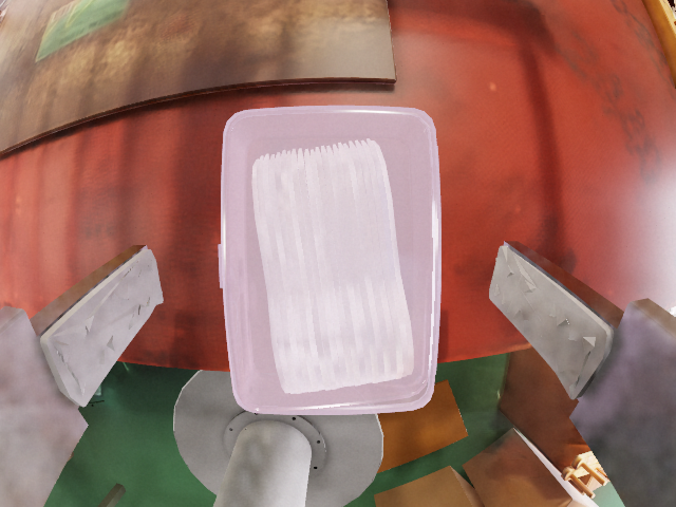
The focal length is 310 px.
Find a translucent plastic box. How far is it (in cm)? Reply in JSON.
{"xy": [288, 239], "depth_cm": 7.7}
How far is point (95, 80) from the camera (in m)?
0.092
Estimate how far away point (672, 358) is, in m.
0.022
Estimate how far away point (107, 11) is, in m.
0.090
